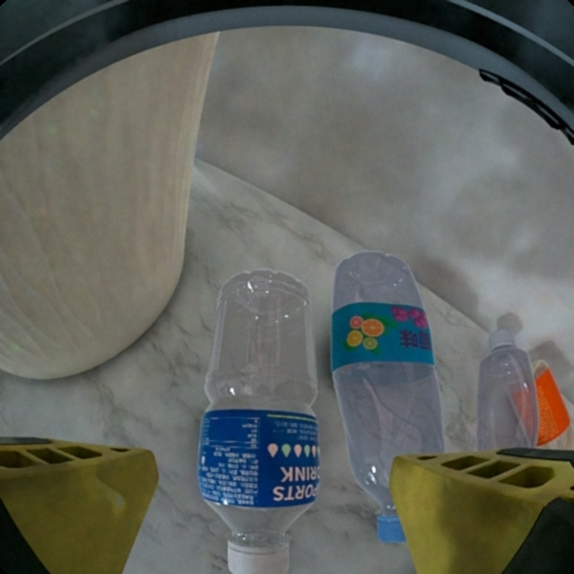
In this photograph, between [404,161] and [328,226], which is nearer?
[404,161]

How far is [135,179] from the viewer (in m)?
0.090

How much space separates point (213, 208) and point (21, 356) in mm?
227

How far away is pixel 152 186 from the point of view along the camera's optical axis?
0.105m

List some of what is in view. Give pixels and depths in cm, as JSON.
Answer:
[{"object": "plastic bottle without label", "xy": [499, 390], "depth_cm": 18.4}]

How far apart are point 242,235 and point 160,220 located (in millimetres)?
140

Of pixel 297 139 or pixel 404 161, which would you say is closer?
pixel 404 161

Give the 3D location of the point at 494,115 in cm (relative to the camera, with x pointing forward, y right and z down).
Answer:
(15.0, 17.0, -14.1)

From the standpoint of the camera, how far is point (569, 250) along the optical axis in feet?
0.557

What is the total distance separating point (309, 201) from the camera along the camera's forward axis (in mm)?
302

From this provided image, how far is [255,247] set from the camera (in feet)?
0.849

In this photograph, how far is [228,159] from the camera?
0.315 meters

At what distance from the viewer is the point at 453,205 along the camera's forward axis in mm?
222

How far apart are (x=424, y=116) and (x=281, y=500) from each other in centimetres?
28.0

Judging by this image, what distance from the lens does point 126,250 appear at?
11.2 cm

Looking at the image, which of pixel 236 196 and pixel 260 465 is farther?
pixel 236 196

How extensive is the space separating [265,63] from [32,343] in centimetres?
29.7

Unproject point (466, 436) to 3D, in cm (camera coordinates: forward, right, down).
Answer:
(19.1, 16.6, 13.8)
